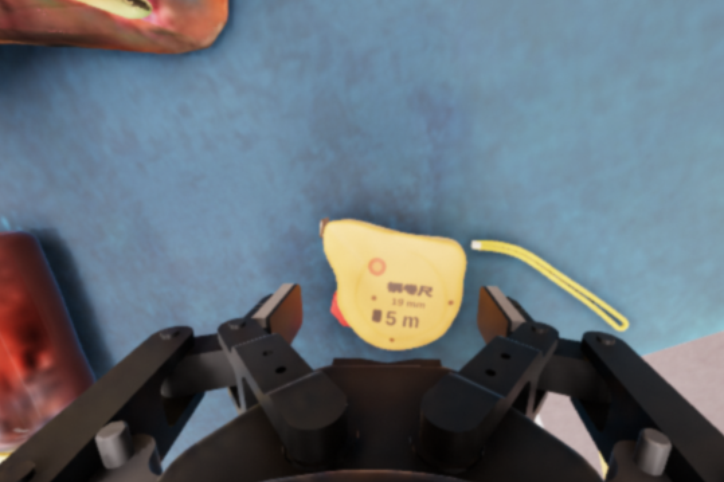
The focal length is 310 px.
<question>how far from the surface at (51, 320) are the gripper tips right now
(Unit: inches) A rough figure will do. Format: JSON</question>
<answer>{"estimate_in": 8}</answer>
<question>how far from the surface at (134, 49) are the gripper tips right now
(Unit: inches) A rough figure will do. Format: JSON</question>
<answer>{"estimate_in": 7}</answer>
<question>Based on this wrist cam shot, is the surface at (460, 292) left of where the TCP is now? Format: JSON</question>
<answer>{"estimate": false}</answer>
